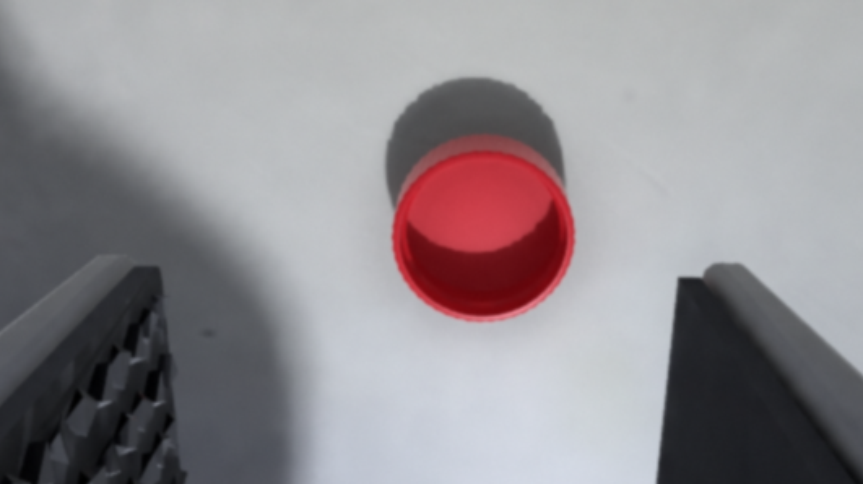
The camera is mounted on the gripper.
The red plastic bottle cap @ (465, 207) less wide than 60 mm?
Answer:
Yes.
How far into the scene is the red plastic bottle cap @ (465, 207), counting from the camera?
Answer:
171 mm.
